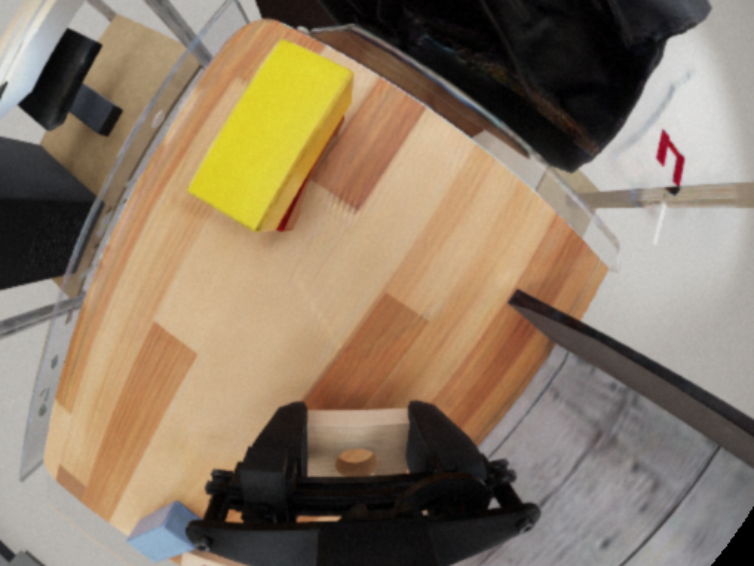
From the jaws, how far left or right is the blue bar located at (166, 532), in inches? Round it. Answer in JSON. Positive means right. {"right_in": -5}
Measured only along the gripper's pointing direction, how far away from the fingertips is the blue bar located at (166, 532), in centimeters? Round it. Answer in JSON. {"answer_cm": 1}
